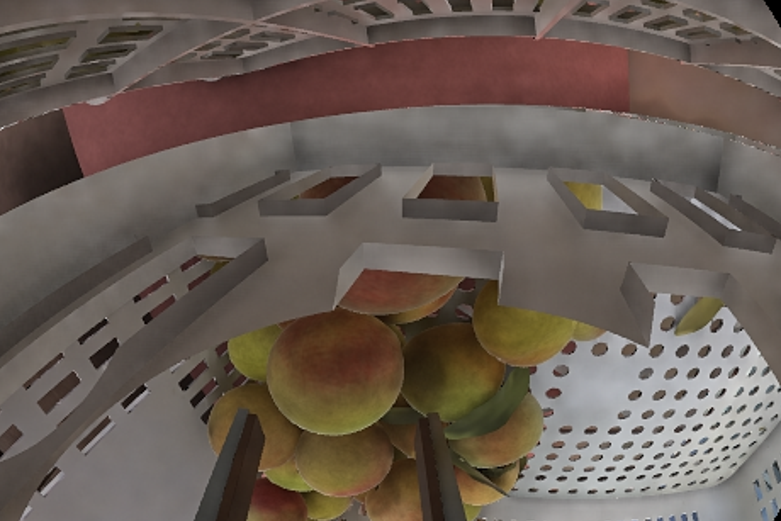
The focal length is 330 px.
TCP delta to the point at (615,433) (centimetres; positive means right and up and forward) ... 20, -10, 4
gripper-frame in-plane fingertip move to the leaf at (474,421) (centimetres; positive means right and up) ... 6, -4
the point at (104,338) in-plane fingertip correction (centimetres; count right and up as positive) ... -12, 1
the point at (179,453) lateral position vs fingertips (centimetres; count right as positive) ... -11
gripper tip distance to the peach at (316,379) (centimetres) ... 2
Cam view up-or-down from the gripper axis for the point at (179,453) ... down
